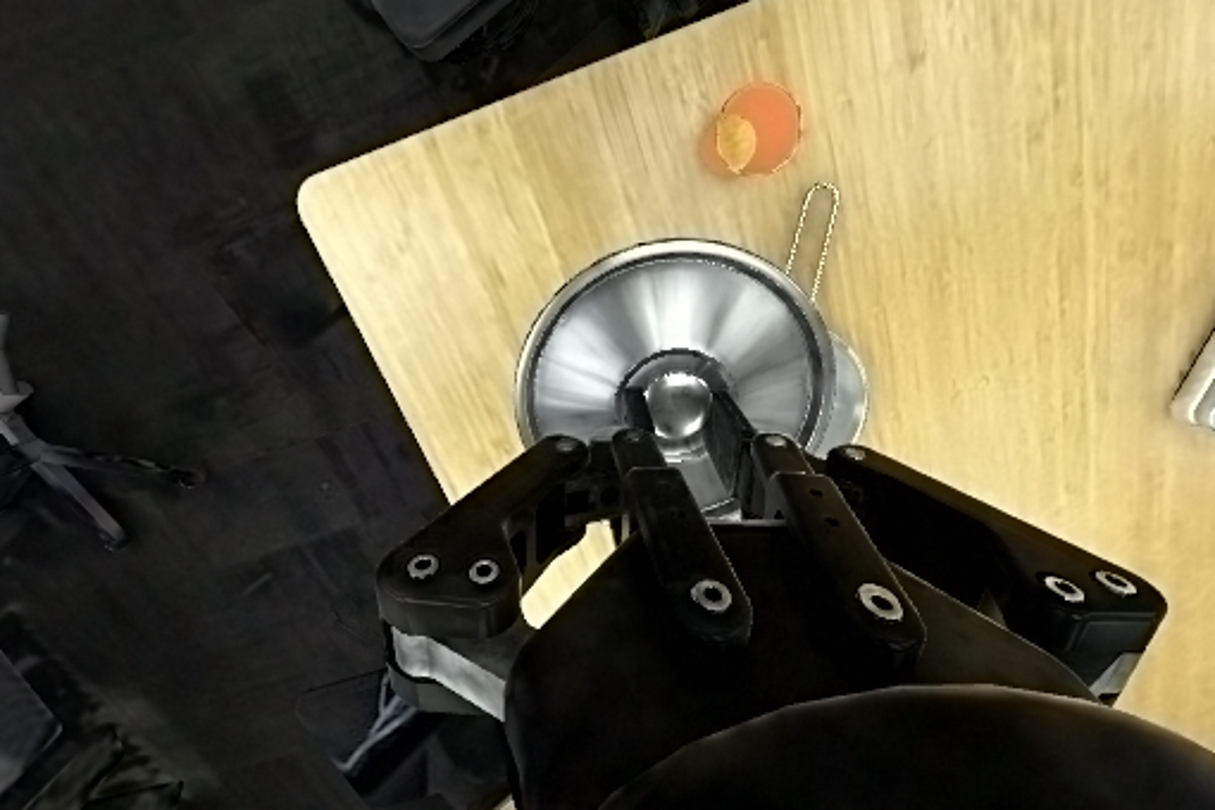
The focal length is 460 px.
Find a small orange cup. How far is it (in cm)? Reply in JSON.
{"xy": [761, 110], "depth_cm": 24.1}
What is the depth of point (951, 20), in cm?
25.0
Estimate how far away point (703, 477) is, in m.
0.18
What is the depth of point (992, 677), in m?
0.06
